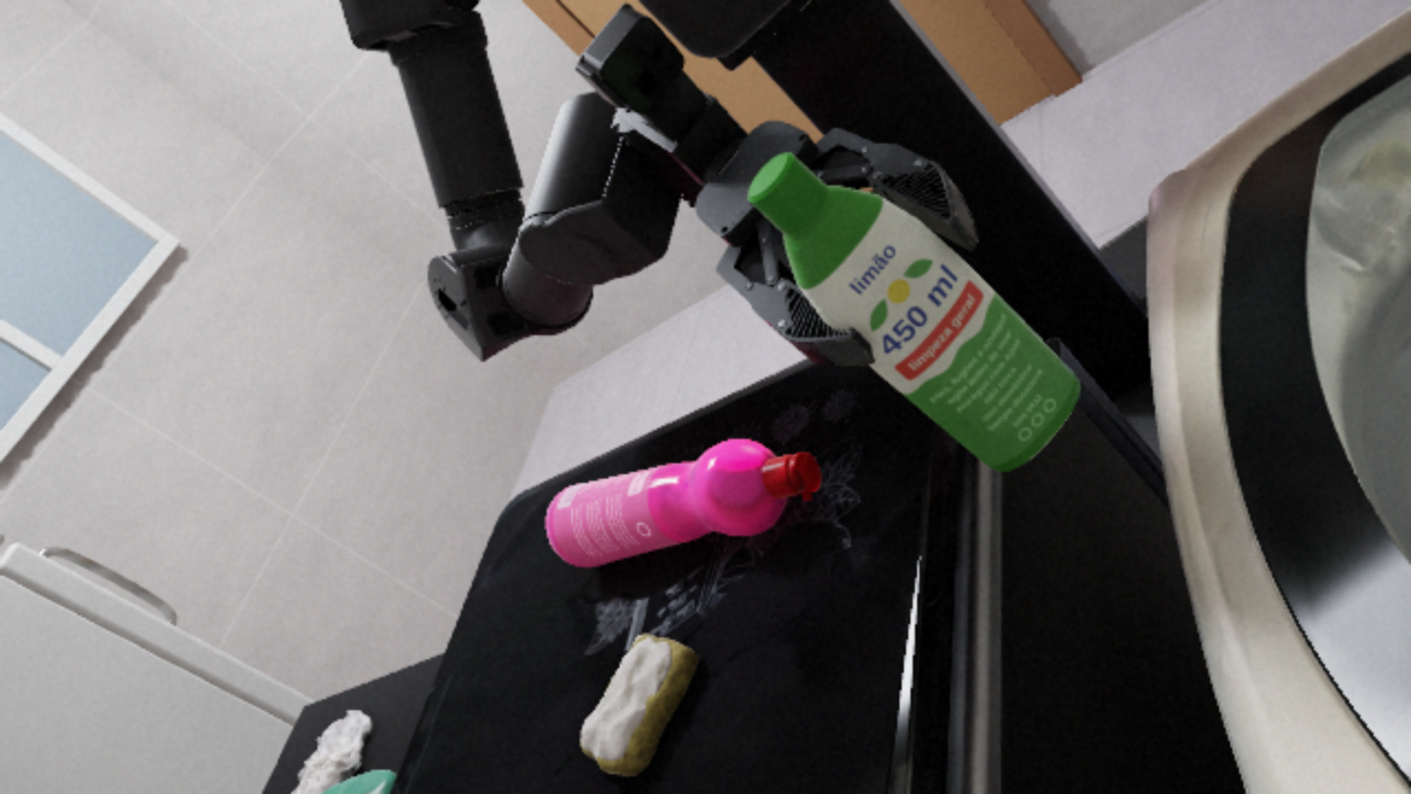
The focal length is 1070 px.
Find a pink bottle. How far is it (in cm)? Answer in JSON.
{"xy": [752, 486], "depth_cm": 73.0}
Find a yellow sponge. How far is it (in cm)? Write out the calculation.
Location: (633, 700)
Opposite edges: (603, 769), (670, 639)
Size in pixels = √((670 - 603)² + (769 - 639)²) = 146 px
Physical size ≈ 9.5 cm
Distance from the camera = focal length · physical size / size in pixels = 1070 · 9.5 / 146 = 69.6 cm
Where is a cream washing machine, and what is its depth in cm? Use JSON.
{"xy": [1326, 748], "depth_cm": 46.5}
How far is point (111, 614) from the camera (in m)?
1.803
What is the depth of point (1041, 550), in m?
0.731
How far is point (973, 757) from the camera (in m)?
0.588
